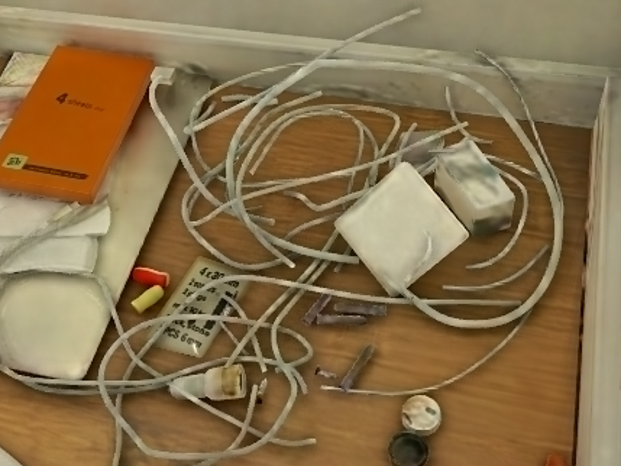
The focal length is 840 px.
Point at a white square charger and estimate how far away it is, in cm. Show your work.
Position in the image: (403, 239)
Edges: (361, 259), (438, 197)
Apparent size = √((438 - 361)² + (259 - 197)²) = 99 px
Real size ≈ 7.1 cm
Distance = focal length × real size / apparent size = 840 × 7.1 / 99 = 60.2 cm
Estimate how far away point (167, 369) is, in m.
0.607
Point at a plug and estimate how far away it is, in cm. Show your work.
Position in the image: (212, 385)
Edges: (182, 389), (246, 380)
Apparent size = √((246 - 182)² + (389 - 380)²) = 65 px
Real size ≈ 4.4 cm
Distance = focal length × real size / apparent size = 840 × 4.4 / 65 = 56.9 cm
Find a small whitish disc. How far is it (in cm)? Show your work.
Position in the image: (427, 413)
Edges: (401, 415), (441, 415)
Apparent size = 441 - 401 = 40 px
Real size ≈ 2.6 cm
Distance = focal length × real size / apparent size = 840 × 2.6 / 40 = 54.6 cm
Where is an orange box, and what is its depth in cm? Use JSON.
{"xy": [70, 141], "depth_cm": 71.1}
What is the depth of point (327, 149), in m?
0.721
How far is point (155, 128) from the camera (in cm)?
74.1
